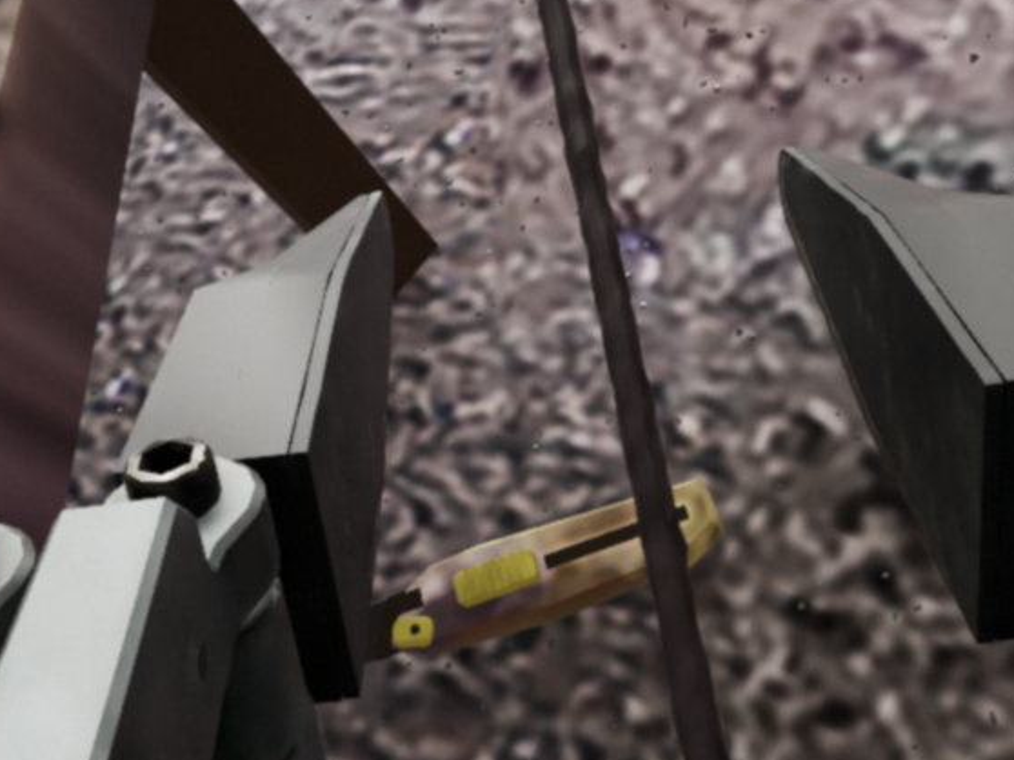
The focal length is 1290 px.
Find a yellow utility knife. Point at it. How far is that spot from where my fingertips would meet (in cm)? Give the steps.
Where the fingertips would meet: pixel (582, 194), depth ≈ 13.9 cm
Yellow utility knife: pixel (522, 571), depth ≈ 38.0 cm
Ahead = object depth − fingertip depth = 38.0 − 13.9 = 24.1 cm
Right of the fingertips ≈ 0.3 cm
Down from the fingertips ≈ 10.6 cm
Straight-line distance = √(ahead² + right² + down²) = √(24.1² + 0.3² + 10.6²) = 26.3 cm
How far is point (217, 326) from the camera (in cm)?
9.8
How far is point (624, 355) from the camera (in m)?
0.154
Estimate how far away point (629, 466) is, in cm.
14.8
